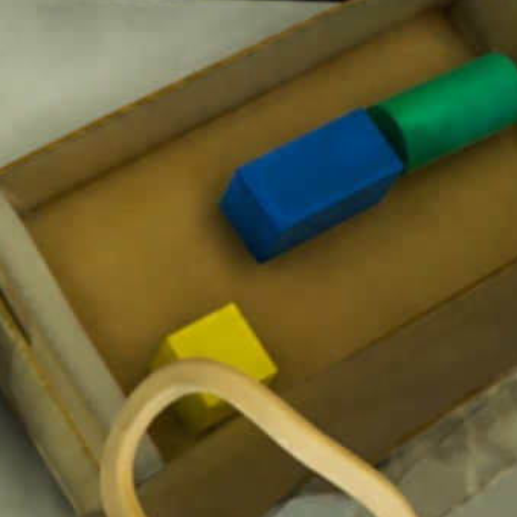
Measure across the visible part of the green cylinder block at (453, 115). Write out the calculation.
True size ≈ 2.9 cm
Endpoints: (436, 77), (467, 144)
Size in the image = √((467 - 436)² + (144 - 77)²) = 74 px
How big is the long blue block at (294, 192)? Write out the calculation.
True size ≈ 6.5 cm
Endpoints: (232, 225), (388, 144)
Size in the image = √((388 - 232)² + (225 - 144)²) = 176 px
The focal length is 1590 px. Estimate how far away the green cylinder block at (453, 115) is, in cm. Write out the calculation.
Depth = focal length · true size / size in the image = 1590 · 2.9 / 74 = 62.3 cm
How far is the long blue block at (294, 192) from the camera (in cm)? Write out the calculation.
Depth = focal length · true size / size in the image = 1590 · 6.5 / 176 = 58.7 cm
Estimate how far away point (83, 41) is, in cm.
62.7
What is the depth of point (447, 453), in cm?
40.3
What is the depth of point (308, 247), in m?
0.606
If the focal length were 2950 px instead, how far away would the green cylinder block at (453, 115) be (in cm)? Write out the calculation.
Depth = focal length · true size / size in the image = 2950 · 2.9 / 74 = 115.6 cm
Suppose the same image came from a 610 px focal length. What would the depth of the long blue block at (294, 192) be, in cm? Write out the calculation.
Depth = focal length · true size / size in the image = 610 · 6.5 / 176 = 22.5 cm
